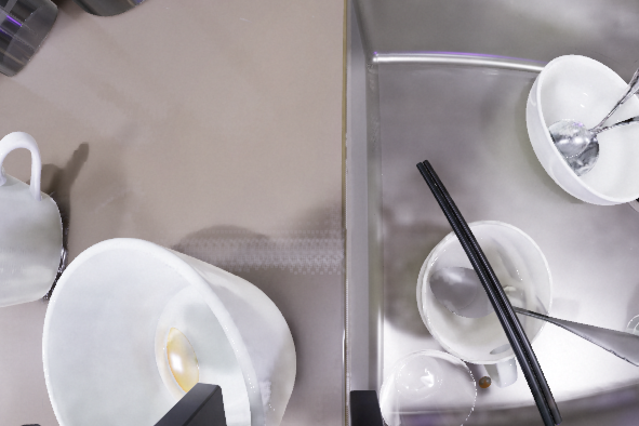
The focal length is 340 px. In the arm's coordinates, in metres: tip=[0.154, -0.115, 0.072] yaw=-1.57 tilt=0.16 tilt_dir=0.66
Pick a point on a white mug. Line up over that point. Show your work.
White mug: pixel (8, 262)
Where the gripper would land: (321, 370)
Offset right in the image ≈ -0.166 m
Offset up in the image ≈ 0.045 m
Image right, in the arm's axes = (cos(yaw), sin(yaw)) = (cos(-1.57), sin(-1.57)) = (0.001, -1.000)
Image up, in the arm's axes = (-sin(yaw), cos(yaw)) = (1.000, 0.001)
Move = offset right × image right + offset up × image up = -0.166 × (0.001, -1.000) + 0.045 × (1.000, 0.001) = (0.045, 0.166) m
Goal = tip + move = (0.154, -0.115) + (0.045, 0.166) = (0.199, 0.051) m
Distance to move = √(0.045² + 0.166²) = 0.172 m
Lined up already (within 0.02 m)? 0.172 ≥ 0.02, so no
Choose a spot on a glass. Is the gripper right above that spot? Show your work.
Glass: pixel (415, 398)
Where the gripper would land: (321, 370)
Offset right in the image ≈ 0.057 m
Offset up in the image ≈ -0.070 m
Image right, in the arm's axes = (cos(yaw), sin(yaw)) = (cos(-1.57), sin(-1.57)) = (0.001, -1.000)
Image up, in the arm's axes = (-sin(yaw), cos(yaw)) = (1.000, 0.001)
Move = offset right × image right + offset up × image up = 0.057 × (0.001, -1.000) + (-0.070) × (1.000, 0.001) = (-0.070, -0.057) m
Goal = tip + move = (0.154, -0.115) + (-0.070, -0.057) = (0.084, -0.172) m
Distance to move = √((-0.070)² + (-0.057)²) = 0.090 m
Lined up (within 0.02 m)? 0.090 ≥ 0.02, so no
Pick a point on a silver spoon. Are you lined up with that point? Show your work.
Silver spoon: pixel (636, 83)
Where the gripper would land: (321, 370)
Offset right in the image ≈ 0.319 m
Offset up in the image ≈ 0.248 m
Image right, in the arm's axes = (cos(yaw), sin(yaw)) = (cos(-1.57), sin(-1.57)) = (0.001, -1.000)
Image up, in the arm's axes = (-sin(yaw), cos(yaw)) = (1.000, 0.001)
Move = offset right × image right + offset up × image up = 0.319 × (0.001, -1.000) + 0.248 × (1.000, 0.001) = (0.248, -0.319) m
Goal = tip + move = (0.154, -0.115) + (0.248, -0.319) = (0.402, -0.434) m
Distance to move = √(0.248² + (-0.319)²) = 0.404 m
Lined up (within 0.02 m)? 0.404 ≥ 0.02, so no
